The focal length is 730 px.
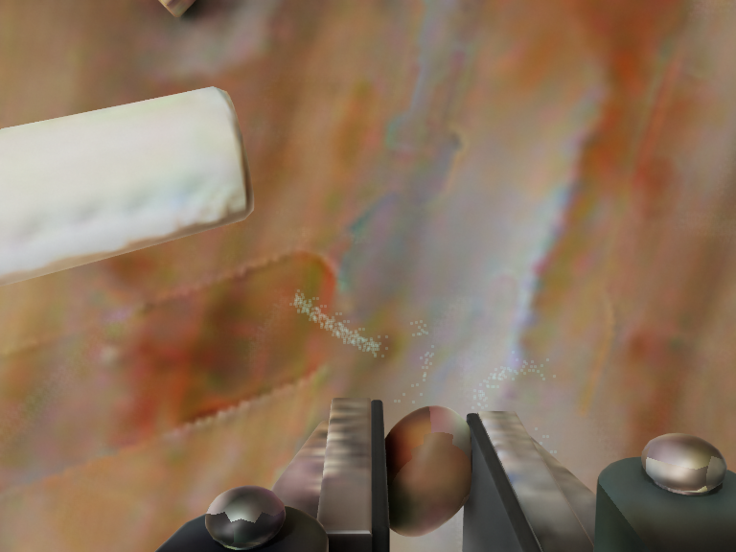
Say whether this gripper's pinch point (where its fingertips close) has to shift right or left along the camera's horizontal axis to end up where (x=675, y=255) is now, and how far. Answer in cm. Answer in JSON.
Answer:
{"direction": "right", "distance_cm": 7.3}

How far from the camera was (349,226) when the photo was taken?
18.1cm

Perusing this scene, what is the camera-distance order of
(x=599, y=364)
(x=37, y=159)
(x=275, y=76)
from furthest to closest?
(x=599, y=364) > (x=275, y=76) > (x=37, y=159)

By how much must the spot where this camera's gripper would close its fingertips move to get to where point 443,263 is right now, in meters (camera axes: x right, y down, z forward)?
(0.012, -0.029, 0.088)

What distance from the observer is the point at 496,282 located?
0.613 feet

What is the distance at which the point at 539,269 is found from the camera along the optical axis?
18.7cm

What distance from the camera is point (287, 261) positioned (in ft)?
0.592

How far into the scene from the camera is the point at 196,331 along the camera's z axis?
0.595ft

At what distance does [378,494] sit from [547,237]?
131 mm

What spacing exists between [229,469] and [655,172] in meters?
0.133

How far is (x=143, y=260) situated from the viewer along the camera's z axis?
17.7 centimetres

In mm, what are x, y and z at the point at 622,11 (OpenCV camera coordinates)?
(62, -65, 178)

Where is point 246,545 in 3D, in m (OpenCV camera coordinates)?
(-0.008, 0.019, 0.050)

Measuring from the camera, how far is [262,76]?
6.80 inches

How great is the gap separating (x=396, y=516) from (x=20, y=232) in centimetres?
5.5

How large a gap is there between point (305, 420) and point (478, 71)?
9.8 cm

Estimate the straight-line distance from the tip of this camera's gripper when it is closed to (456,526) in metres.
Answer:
0.110

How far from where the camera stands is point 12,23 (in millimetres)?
165

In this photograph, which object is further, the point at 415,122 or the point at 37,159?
the point at 415,122

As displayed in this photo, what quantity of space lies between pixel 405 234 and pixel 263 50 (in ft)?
0.183

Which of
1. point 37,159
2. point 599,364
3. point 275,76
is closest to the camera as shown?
point 37,159

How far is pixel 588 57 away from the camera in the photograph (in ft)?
0.589

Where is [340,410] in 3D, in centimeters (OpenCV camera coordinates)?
(-0.3, 1.7, 8.9)

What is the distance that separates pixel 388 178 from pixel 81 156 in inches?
4.21

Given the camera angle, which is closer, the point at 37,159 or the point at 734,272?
the point at 37,159

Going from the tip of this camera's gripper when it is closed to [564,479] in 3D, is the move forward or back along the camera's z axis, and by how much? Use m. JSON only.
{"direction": "back", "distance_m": 0.018}

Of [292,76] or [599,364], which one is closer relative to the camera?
[292,76]
